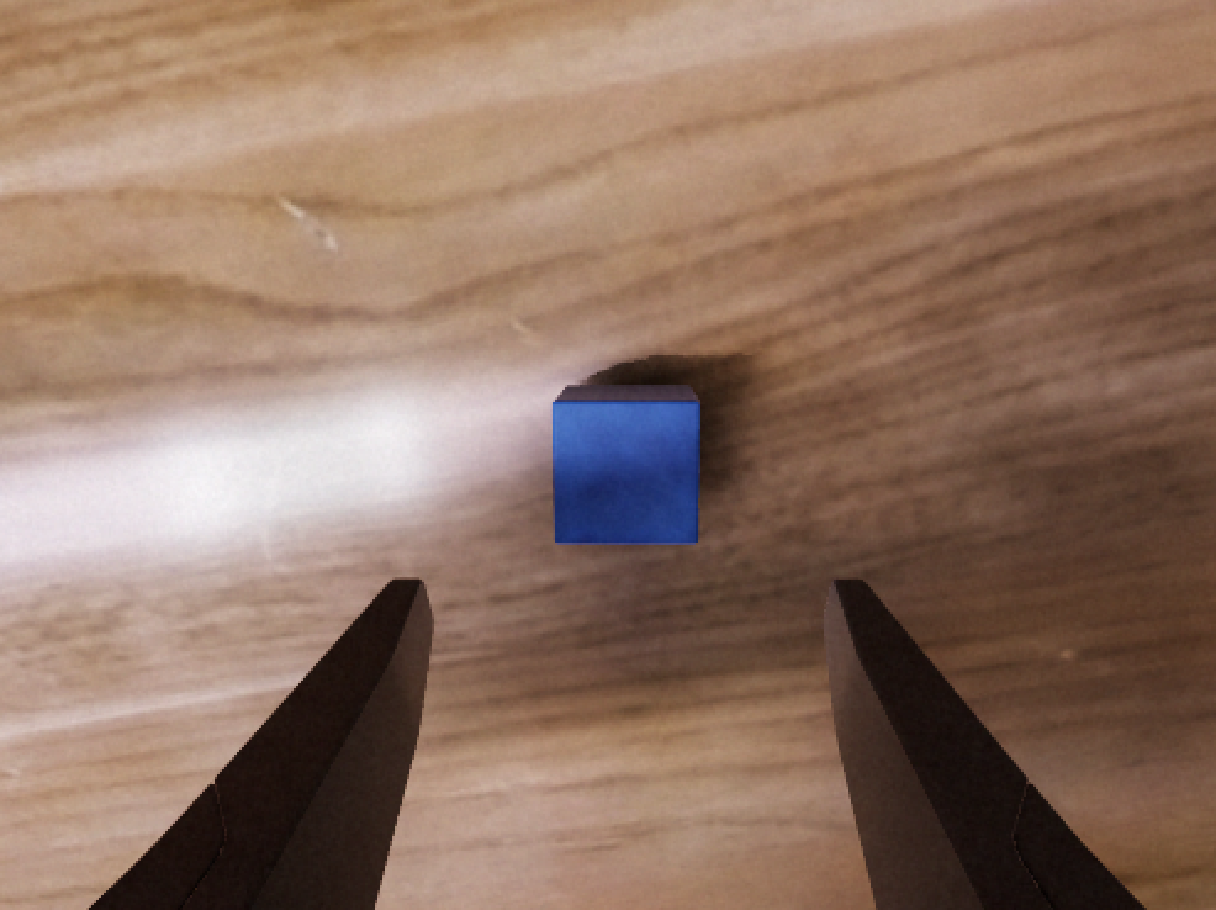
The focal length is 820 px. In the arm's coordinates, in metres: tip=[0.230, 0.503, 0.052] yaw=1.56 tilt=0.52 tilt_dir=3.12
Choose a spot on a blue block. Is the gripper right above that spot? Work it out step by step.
Blue block: pixel (617, 496)
Going straight down, the gripper lands at: (630, 543)
Offset right in the image ≈ -0.002 m
Offset up in the image ≈ 0.008 m
Image right, in the arm's axes = (cos(yaw), sin(yaw)) = (cos(1.56), sin(1.56)) = (0.011, 1.000)
Image up, in the arm's axes = (-sin(yaw), cos(yaw)) = (-1.000, 0.011)
Move = offset right * image right + offset up * image up = -0.002 * (0.011, 1.000) + 0.008 * (-1.000, 0.011) = (-0.008, -0.002) m
Target = tip + move = (0.230, 0.503) + (-0.008, -0.002) = (0.222, 0.501) m
Distance to move = sqrt((-0.008)^2 + (-0.002)^2) = 0.008 m
Lined up (within 0.02 m)? 0.008 < 0.02, so yes
